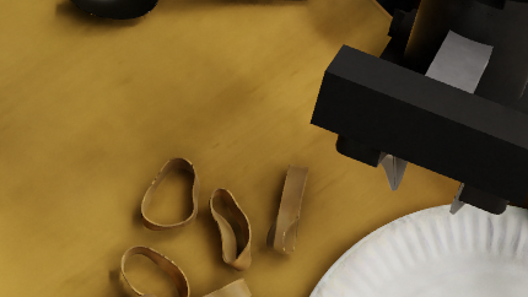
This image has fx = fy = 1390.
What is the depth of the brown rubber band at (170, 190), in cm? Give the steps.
True span ≈ 4.6 cm
Edge pixels: (170, 158), (170, 229)
Span in the image = 229 − 158 = 71 px
Depth = focal length × true span / span in the image = 1390 × 4.6 / 71 = 90.1 cm
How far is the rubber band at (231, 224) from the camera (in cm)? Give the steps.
True span ≈ 5.3 cm
Edge pixels: (222, 187), (244, 270)
Span in the image = √((244 − 222)² + (270 − 187)²) = 86 px
Depth = focal length × true span / span in the image = 1390 × 5.3 / 86 = 85.7 cm
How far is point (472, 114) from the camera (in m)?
0.54
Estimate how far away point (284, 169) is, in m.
0.86
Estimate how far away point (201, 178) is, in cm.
86.0
